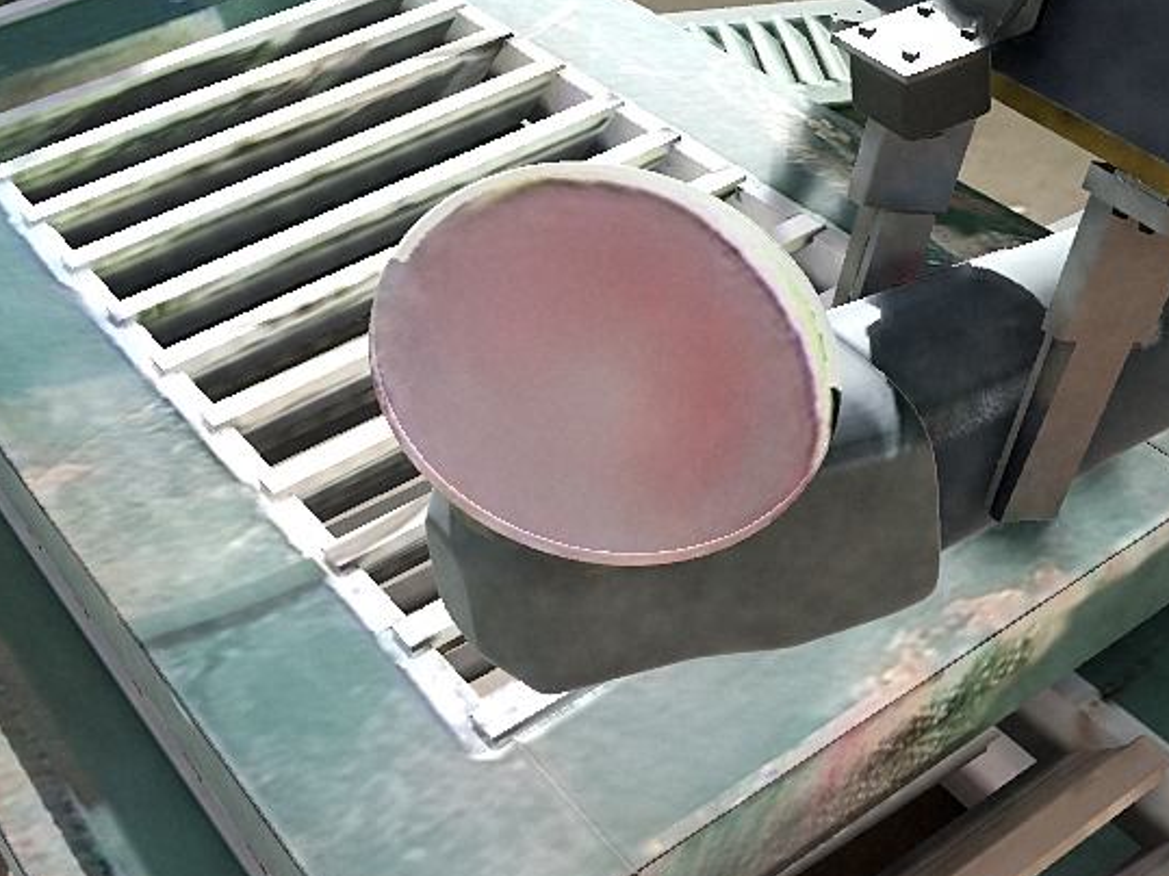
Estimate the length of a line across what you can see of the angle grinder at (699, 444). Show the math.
Real size ~ 10.3 cm
Opposite edges: (668, 665), (733, 206)
Apparent size = sqrt((733 - 668)**2 + (665 - 206)**2) = 464 px
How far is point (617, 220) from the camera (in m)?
0.390
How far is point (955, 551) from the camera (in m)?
0.522
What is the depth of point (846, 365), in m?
0.429
